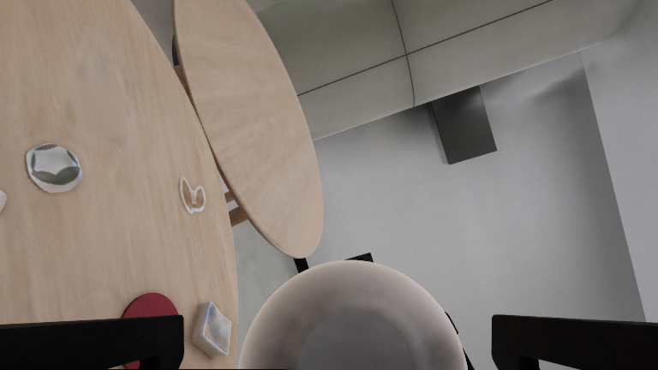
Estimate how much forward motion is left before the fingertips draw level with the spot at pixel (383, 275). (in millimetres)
10 millimetres
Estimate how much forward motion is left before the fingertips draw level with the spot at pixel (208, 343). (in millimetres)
319 millimetres
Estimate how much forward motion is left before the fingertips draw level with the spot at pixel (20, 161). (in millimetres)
190 millimetres
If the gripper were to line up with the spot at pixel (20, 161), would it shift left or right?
left
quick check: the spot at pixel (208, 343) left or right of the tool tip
left
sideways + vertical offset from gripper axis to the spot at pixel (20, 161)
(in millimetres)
left 284 millimetres; up 66 millimetres
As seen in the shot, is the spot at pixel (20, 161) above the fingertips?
yep
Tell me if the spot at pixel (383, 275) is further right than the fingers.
yep
